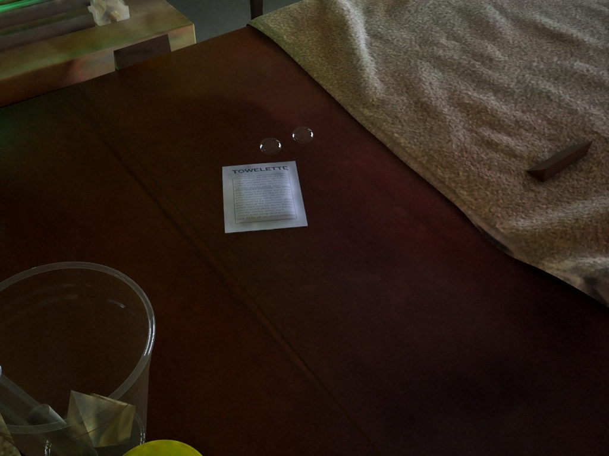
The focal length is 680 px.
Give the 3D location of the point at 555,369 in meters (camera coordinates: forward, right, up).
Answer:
(0.436, 0.161, -0.090)

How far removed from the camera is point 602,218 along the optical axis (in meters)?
0.52

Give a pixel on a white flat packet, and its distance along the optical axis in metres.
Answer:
(267,187), 0.550 metres

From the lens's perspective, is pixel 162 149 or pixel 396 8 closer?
pixel 162 149

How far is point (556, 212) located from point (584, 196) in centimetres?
3.5

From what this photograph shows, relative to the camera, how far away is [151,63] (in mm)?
688

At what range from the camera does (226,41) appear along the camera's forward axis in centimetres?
72.1

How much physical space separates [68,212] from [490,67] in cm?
42.5

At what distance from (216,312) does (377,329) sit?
110 mm

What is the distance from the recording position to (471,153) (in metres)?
0.58

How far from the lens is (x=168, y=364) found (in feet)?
1.43

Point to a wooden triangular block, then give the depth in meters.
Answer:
(556, 164), 0.550 meters

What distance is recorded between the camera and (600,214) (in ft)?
1.70

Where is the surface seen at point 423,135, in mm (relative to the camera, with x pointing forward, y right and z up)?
(593, 103, 81)

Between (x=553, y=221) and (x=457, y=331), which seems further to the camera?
(x=553, y=221)

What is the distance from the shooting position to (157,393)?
16.53 inches

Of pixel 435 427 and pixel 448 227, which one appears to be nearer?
pixel 435 427

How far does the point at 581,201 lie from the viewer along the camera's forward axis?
21.23 inches

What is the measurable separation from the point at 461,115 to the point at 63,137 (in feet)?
1.17
